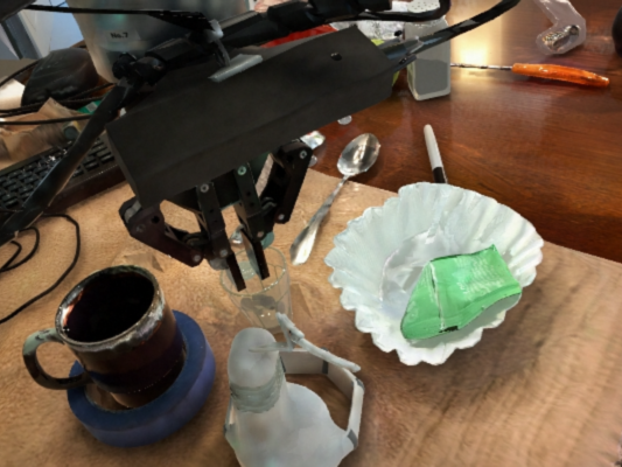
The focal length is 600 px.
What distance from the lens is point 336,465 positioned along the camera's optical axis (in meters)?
0.368

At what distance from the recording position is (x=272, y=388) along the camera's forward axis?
31.8 cm

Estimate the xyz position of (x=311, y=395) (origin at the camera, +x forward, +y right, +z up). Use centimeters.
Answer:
(36.2, 0.0, -9.8)

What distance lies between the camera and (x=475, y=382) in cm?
40.8

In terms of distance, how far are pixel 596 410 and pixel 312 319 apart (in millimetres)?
208

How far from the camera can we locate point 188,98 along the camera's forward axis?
10.60 inches

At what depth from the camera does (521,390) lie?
39.9 centimetres

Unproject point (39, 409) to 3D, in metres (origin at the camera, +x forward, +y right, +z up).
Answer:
(0.448, -0.207, -0.134)

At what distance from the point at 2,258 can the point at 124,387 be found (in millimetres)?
285

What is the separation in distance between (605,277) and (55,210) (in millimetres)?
546

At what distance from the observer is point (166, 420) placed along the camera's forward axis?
410 mm

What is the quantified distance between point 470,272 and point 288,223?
0.192 meters

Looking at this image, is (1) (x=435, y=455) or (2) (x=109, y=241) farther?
(2) (x=109, y=241)

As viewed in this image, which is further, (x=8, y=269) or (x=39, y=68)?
(x=39, y=68)

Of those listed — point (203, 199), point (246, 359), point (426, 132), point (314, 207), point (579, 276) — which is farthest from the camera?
point (426, 132)

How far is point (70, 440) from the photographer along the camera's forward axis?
0.429m

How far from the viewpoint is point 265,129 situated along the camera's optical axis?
0.265 meters
